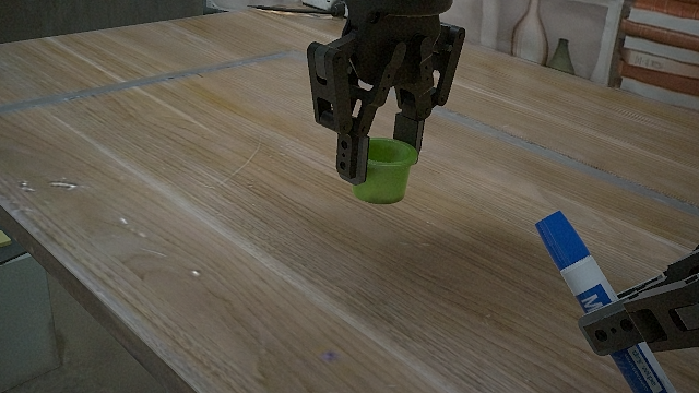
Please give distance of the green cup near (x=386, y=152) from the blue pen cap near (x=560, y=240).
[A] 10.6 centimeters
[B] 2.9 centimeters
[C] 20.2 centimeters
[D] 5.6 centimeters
[C] 20.2 centimeters
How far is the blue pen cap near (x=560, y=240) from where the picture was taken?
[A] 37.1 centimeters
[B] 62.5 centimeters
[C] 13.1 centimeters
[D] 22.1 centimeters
[A] 37.1 centimeters
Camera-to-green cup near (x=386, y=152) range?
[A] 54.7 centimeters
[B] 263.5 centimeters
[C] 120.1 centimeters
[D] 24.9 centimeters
[A] 54.7 centimeters
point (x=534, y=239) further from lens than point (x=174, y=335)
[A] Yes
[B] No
[A] Yes
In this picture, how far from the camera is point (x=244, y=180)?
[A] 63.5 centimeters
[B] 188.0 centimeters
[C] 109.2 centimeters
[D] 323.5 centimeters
[A] 63.5 centimeters
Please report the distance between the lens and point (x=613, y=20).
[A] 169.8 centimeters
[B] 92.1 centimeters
[B] 92.1 centimeters
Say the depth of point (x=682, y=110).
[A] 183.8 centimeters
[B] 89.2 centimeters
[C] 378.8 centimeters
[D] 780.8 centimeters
[B] 89.2 centimeters
